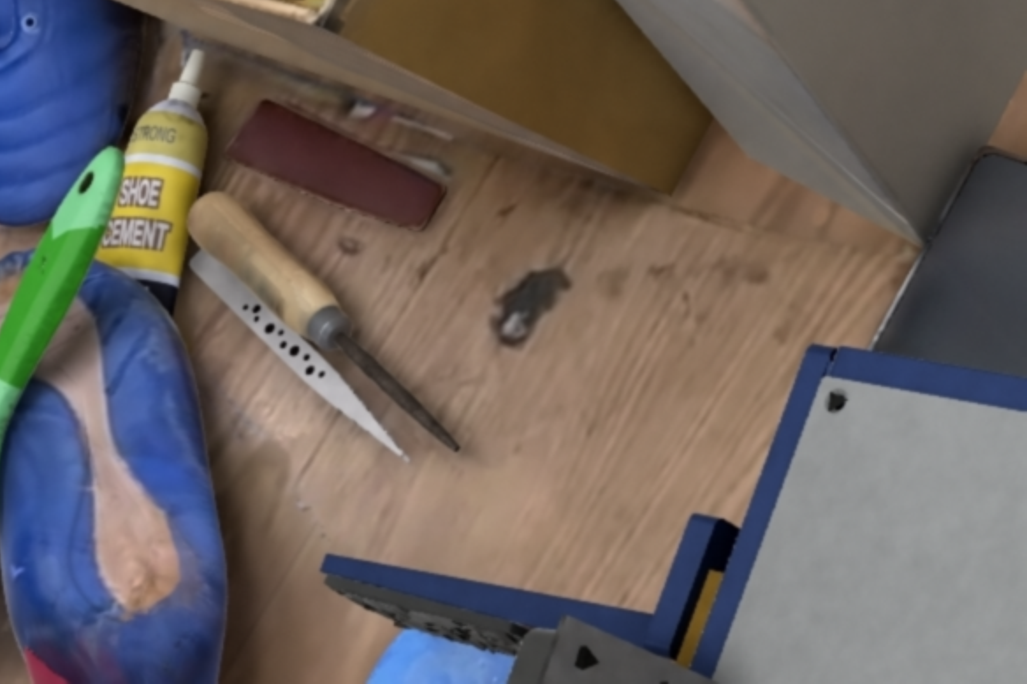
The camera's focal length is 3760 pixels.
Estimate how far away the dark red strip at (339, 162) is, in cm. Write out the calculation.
Physical span: about 2.7 cm
Endpoints: (321, 202), (351, 139)
Span in pixels = sqrt((351 - 321)^2 + (202 - 139)^2) = 70 px
Distance from the camera = focal length * physical span / span in pixels = 3760 * 2.7 / 70 = 145.0 cm
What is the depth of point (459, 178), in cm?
137.1
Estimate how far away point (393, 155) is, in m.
1.391
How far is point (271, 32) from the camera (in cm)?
124.3
